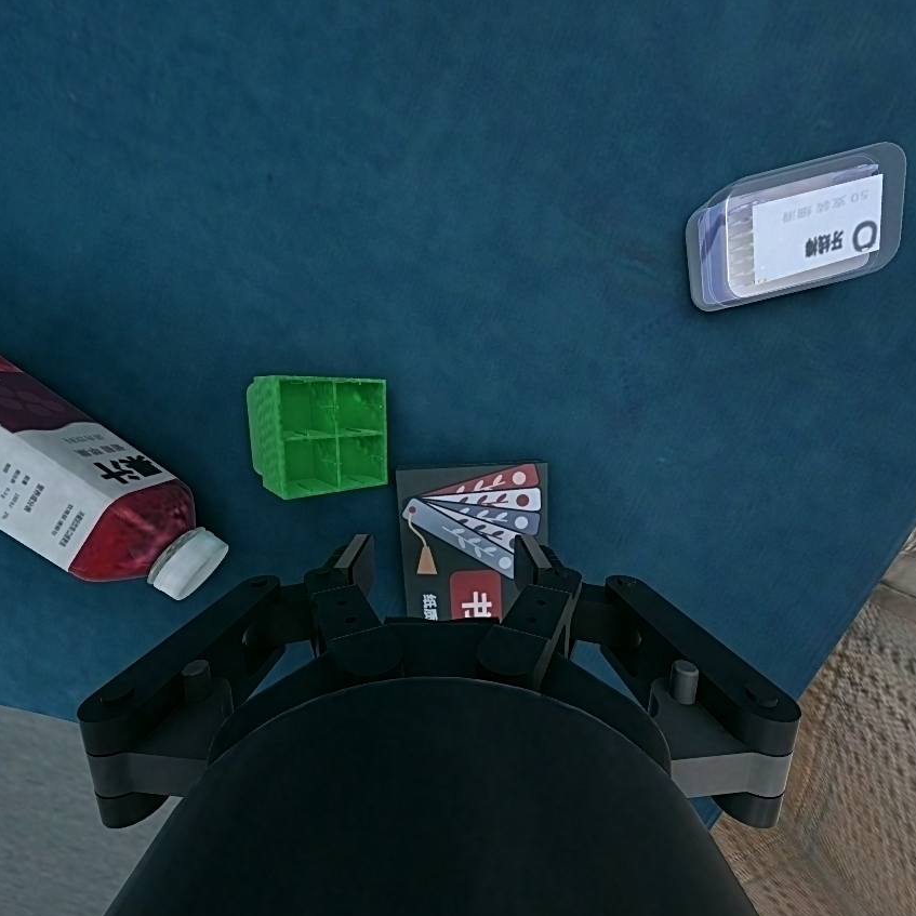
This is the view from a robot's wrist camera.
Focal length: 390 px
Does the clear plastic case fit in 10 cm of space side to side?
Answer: yes
